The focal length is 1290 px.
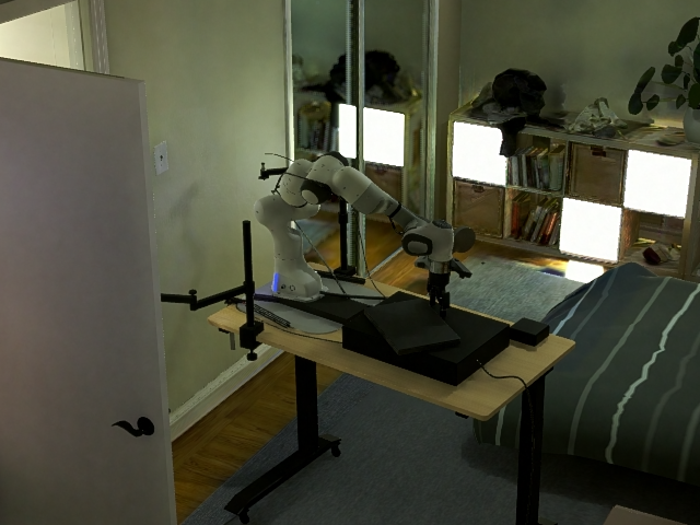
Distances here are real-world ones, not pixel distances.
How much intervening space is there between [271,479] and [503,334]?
1.300 metres

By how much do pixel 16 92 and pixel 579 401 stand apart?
8.601ft

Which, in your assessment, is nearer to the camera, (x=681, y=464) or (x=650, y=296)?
(x=681, y=464)

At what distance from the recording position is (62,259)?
4052 mm

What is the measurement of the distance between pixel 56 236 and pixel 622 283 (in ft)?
10.396

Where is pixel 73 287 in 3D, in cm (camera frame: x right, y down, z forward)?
(-87.3, 7.8, 407.3)

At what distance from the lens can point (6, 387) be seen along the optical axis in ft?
14.494

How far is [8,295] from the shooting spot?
4.240m

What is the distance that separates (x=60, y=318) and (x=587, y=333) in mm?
2621

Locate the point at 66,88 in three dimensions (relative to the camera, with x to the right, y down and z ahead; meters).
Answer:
(-0.833, -0.512, 3.781)

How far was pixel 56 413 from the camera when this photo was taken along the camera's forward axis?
14.236 feet

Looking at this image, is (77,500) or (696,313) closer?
(77,500)

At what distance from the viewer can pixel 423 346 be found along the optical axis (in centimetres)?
436.5

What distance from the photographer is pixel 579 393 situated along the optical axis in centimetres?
530.2

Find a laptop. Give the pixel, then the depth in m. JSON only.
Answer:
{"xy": [399, 322], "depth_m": 4.523}

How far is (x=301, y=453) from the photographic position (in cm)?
543.5

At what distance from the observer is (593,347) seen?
5695mm

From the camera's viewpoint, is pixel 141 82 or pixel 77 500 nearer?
pixel 141 82
